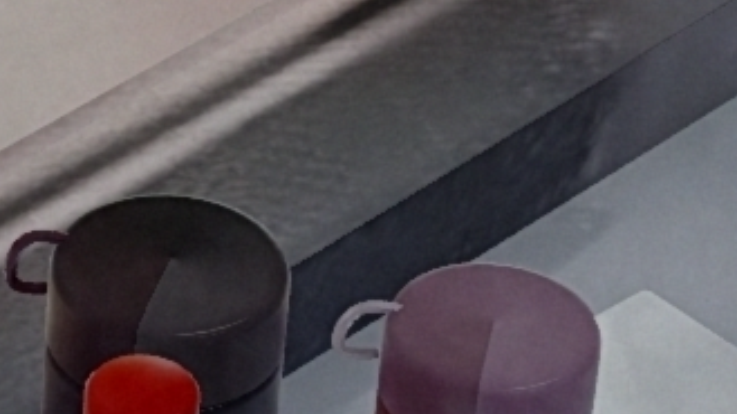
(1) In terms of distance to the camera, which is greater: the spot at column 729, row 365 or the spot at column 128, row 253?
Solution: the spot at column 729, row 365
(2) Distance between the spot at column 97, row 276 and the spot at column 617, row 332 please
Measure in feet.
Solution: roughly 1.2 feet
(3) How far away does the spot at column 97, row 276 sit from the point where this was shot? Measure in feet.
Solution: roughly 5.2 feet
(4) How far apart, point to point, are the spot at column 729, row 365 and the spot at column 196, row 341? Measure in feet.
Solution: roughly 1.2 feet
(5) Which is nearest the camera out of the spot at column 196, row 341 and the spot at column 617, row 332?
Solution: the spot at column 196, row 341
